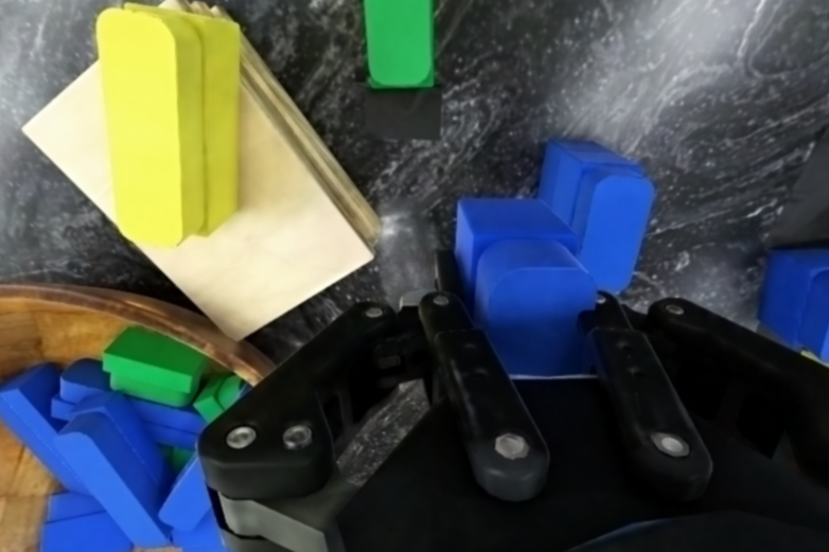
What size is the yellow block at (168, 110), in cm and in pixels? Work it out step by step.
Actual size ≈ 9.6 cm
Endpoints: (168, 8), (168, 247)
Size in pixels = 247 − 8 = 239 px
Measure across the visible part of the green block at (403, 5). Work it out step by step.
Actual size ≈ 2.9 cm
Endpoints: (364, 7), (432, 5)
Size in pixels = √((432 − 364)² + (7 − 5)²) = 68 px
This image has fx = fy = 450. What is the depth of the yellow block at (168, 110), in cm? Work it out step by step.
Depth = focal length × actual size / size in pixels = 450 × 9.6 / 239 = 18.1 cm
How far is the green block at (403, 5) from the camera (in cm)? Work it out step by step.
Depth = focal length × actual size / size in pixels = 450 × 2.9 / 68 = 19.2 cm
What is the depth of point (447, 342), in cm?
9.9
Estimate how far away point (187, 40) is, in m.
0.171
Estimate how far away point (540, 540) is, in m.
0.064
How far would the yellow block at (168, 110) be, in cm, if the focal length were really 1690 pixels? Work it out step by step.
Depth = focal length × actual size / size in pixels = 1690 × 9.6 / 239 = 67.9 cm
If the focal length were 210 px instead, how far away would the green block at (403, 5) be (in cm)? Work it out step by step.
Depth = focal length × actual size / size in pixels = 210 × 2.9 / 68 = 9.0 cm
